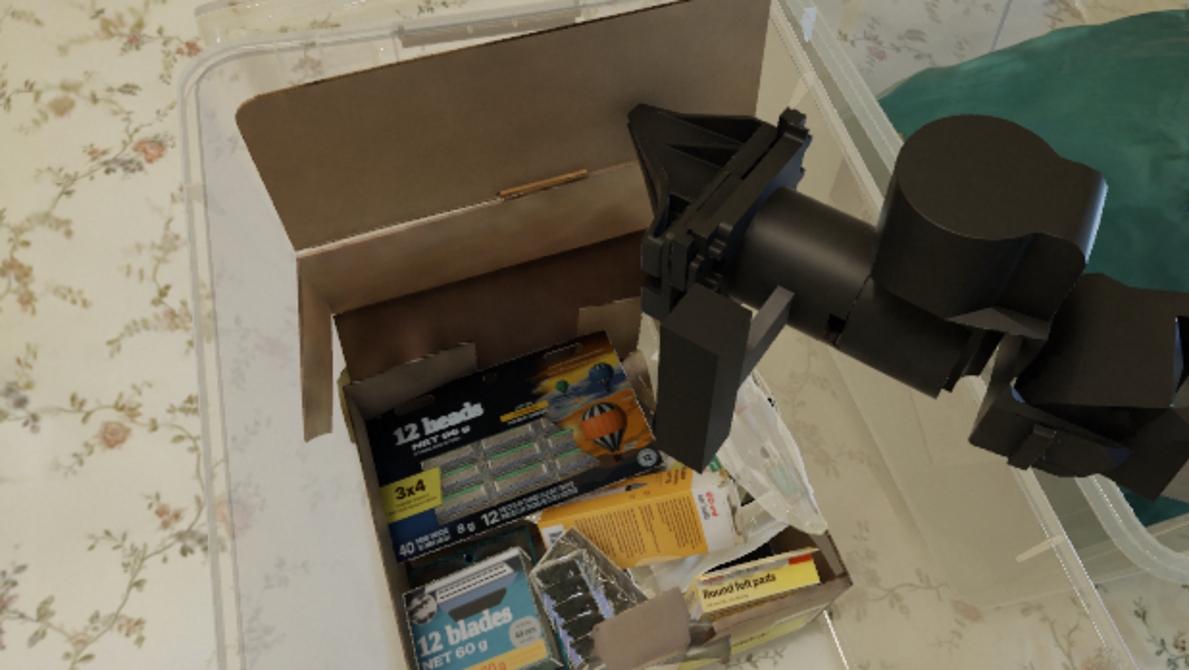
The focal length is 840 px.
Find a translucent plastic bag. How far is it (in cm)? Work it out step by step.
Position in the image: (757, 445)
Edge pixels: (740, 484), (797, 446)
Size in the image = √((797 − 740)² + (484 − 446)²) = 69 px
Real size ≈ 4.7 cm
Distance from the camera = focal length × real size / size in the image = 840 × 4.7 / 69 = 57.2 cm
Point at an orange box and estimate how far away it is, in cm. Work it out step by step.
Position in the image: (685, 503)
Edge pixels: (544, 541), (740, 500)
Size in the image = √((740 − 544)² + (541 − 500)²) = 200 px
Real size ≈ 13.9 cm
Distance from the camera = focal length × real size / size in the image = 840 × 13.9 / 200 = 58.4 cm
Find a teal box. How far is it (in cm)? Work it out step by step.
Position in the image: (458, 661)
Edge pixels: (412, 644), (542, 605)
Size in the image = √((542 − 412)² + (644 − 605)²) = 136 px
Real size ≈ 8.8 cm
Distance from the camera = focal length × real size / size in the image = 840 × 8.8 / 136 = 54.4 cm
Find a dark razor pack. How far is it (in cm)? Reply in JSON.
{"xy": [474, 443], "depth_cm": 62.5}
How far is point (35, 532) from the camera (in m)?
0.607
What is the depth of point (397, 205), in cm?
44.0
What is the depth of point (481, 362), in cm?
69.4
